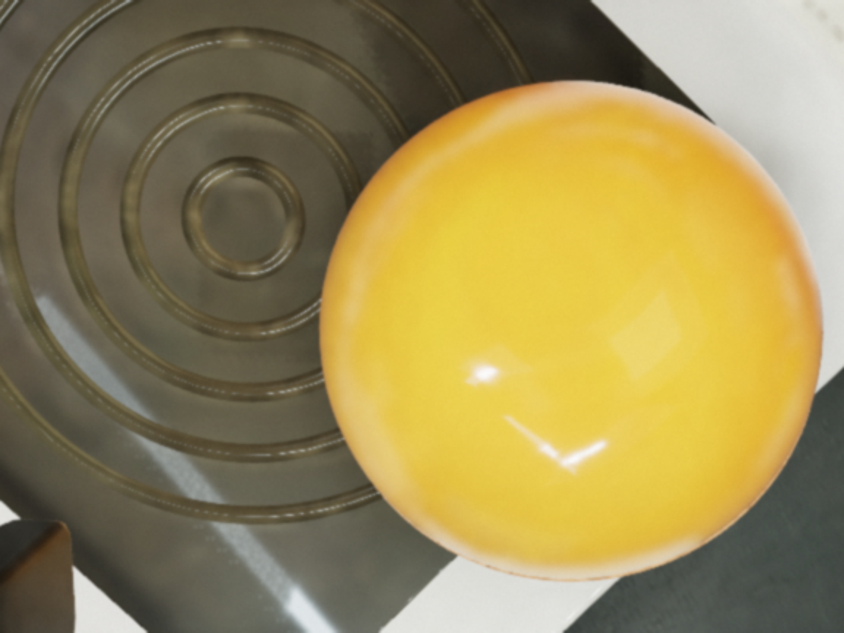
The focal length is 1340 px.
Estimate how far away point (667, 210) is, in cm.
14.3
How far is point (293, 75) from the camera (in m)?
0.190
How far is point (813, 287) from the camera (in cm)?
15.2
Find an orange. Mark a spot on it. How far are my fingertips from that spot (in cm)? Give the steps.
Where the fingertips would meet: at (559, 600), depth ≈ 10.8 cm
Orange: at (611, 265), depth ≈ 14.1 cm
Ahead = object depth - fingertip depth = 14.1 - 10.8 = 3.3 cm
Right of the fingertips ≈ 0.8 cm
Down from the fingertips ≈ -2.8 cm
Distance = √(ahead² + right² + down²) = √(3.3² + 0.8² + (-2.8)²) = 4.4 cm
